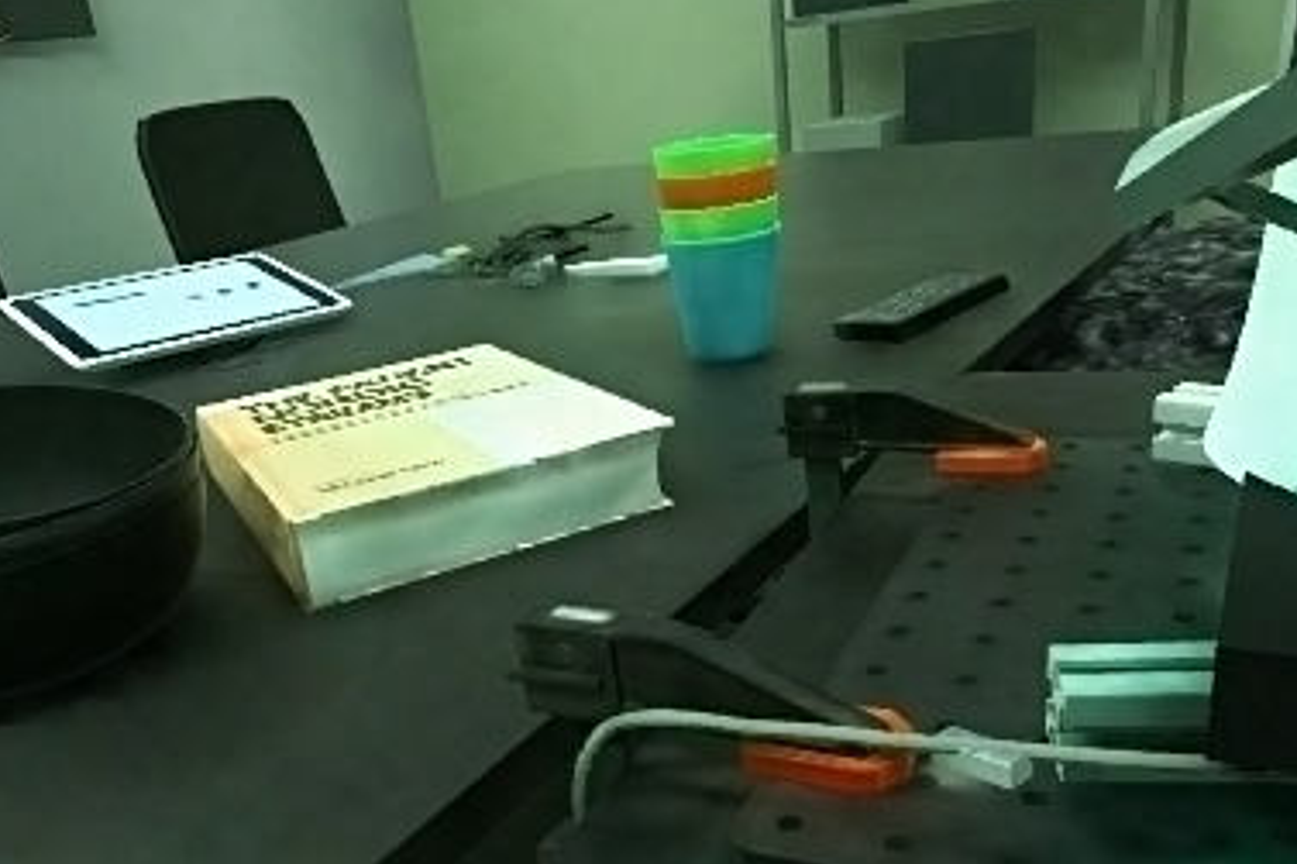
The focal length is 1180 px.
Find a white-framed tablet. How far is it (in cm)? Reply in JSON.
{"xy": [91, 339], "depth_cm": 101.5}
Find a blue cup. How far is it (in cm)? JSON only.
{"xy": [731, 304], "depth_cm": 77.9}
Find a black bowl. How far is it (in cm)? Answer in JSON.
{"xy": [80, 445], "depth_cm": 55.6}
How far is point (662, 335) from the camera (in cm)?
90.7
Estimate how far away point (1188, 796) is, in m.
0.27
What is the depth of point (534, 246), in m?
1.43
